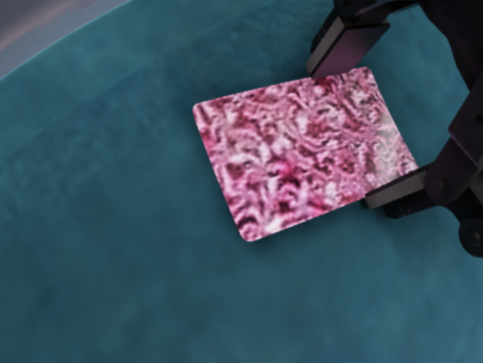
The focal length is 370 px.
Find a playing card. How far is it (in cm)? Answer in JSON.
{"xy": [283, 184], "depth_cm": 13.6}
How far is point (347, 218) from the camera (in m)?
0.143
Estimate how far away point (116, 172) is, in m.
0.126
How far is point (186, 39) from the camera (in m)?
0.145
